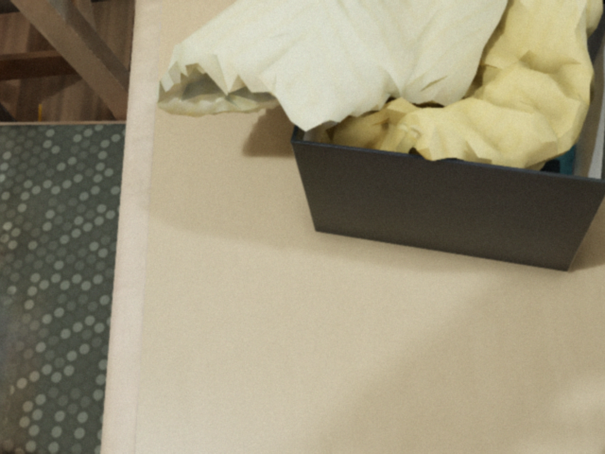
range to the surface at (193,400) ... 437 mm
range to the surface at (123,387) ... 446 mm
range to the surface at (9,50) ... 1600 mm
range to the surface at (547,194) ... 363 mm
